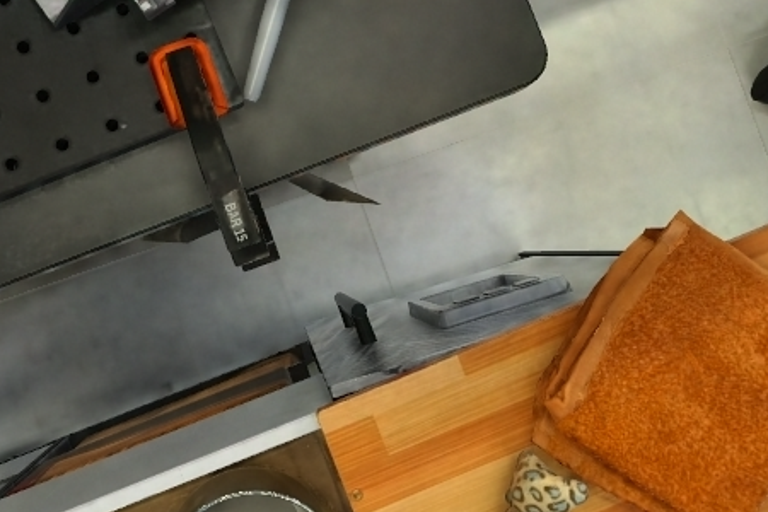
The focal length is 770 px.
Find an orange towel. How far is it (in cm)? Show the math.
Location: (729, 340)
Opposite edges: (617, 497), (760, 266)
Span in pixels = √((760 - 617)² + (497 - 266)²) = 272 px
Real span ≈ 18.7 cm
Distance from the camera = focal length × real span / span in pixels = 770 × 18.7 / 272 = 52.9 cm
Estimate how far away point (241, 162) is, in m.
0.387
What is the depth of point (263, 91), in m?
0.389
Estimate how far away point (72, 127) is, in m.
0.371
